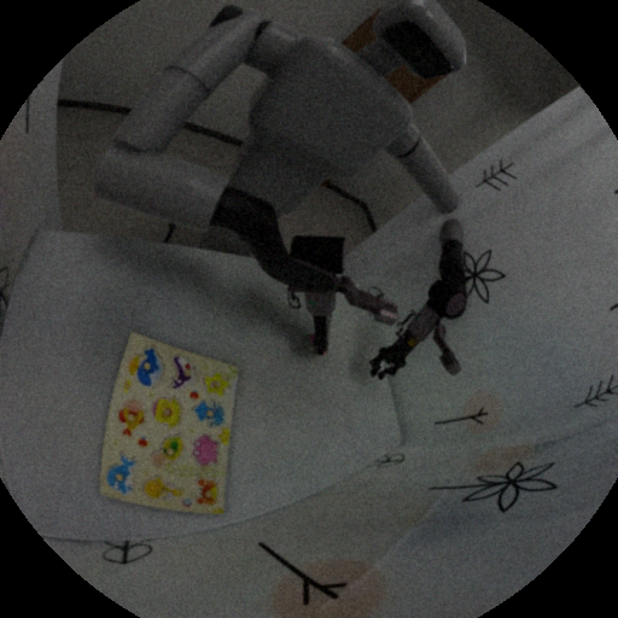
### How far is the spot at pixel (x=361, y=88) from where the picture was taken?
Maybe 26.2 cm.

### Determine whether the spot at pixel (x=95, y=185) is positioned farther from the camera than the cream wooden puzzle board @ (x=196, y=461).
No.

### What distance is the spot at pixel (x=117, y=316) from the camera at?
Somewhere near 35.5 cm.

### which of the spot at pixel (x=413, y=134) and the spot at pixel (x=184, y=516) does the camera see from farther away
The spot at pixel (x=413, y=134) is the farther one.

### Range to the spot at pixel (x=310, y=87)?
Depth: 25.7 cm.

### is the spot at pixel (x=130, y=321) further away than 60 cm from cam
No.

